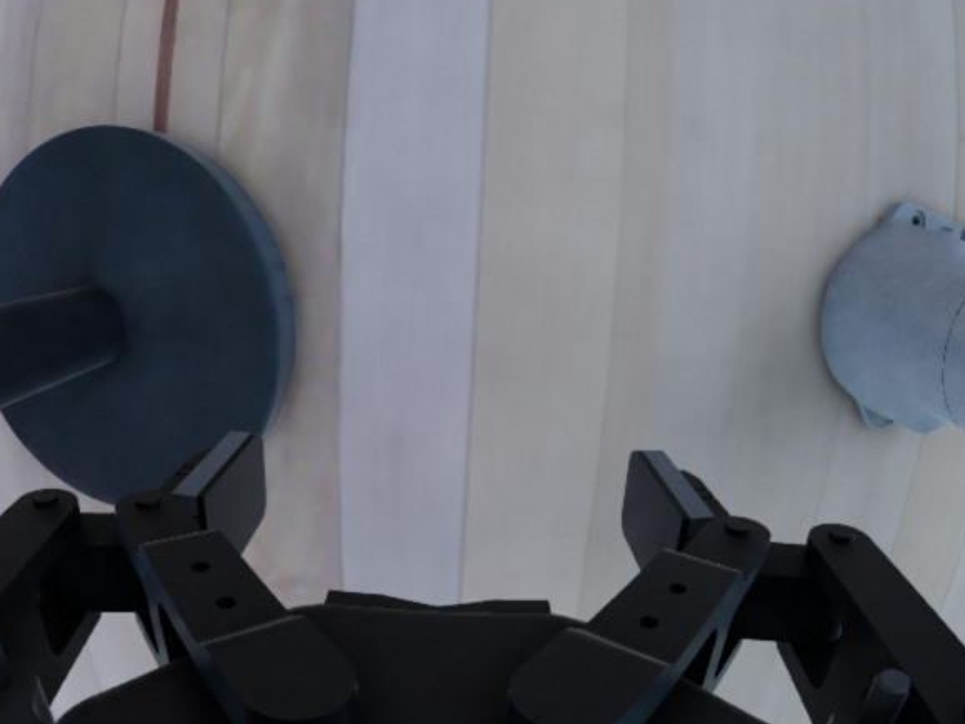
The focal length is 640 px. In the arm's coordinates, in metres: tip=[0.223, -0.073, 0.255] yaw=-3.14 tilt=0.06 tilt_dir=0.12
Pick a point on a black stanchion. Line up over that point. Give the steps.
Black stanchion: at (125, 354)
Going straight down, the gripper lands at: (483, 288)
Offset right in the image ≈ -0.267 m
Offset up in the image ≈ -0.060 m
Image right, in the arm's axes = (cos(yaw), sin(yaw)) = (cos(-3.14), sin(-3.14)) = (-1.000, -0.002)
Image up, in the arm's axes = (-sin(yaw), cos(yaw)) = (0.002, -1.000)
Move = offset right × image right + offset up × image up = -0.267 × (-1.000, -0.002) + (-0.060) × (0.002, -1.000) = (0.267, 0.061) m
New position = tip + move = (0.223, -0.073) + (0.267, 0.061) = (0.490, -0.012) m
Distance to move = √(0.267² + 0.061²) = 0.274 m
Lined up already (within 0.02 m)? 0.274 ≥ 0.02, so no
